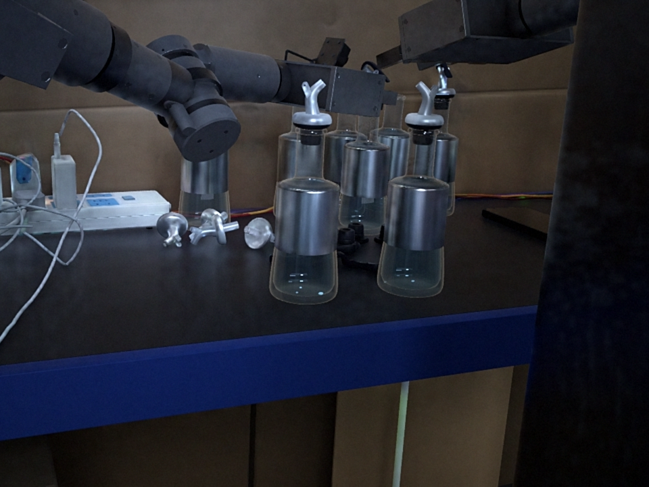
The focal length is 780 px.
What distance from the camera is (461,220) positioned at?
1.045 m

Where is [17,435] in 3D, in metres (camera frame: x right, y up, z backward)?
(-0.218, -0.136, -0.543)

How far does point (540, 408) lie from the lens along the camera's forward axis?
41.8 centimetres

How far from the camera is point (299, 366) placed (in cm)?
62.4

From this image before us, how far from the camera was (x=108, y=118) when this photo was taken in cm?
93.2

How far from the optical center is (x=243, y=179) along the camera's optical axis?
1026mm

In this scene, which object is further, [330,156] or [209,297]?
[330,156]

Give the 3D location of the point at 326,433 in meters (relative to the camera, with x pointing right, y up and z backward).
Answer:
(0.004, -0.337, -1.380)

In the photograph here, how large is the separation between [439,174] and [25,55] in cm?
72.9

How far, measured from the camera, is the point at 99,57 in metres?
0.538

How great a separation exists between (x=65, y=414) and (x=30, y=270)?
23.6 centimetres

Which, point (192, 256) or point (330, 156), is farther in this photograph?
point (330, 156)

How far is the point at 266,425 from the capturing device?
4.344 feet

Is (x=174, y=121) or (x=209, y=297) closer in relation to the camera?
(x=174, y=121)

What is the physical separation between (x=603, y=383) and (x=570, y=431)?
0.037 metres

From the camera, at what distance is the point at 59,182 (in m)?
0.850

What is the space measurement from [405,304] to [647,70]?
0.400 meters
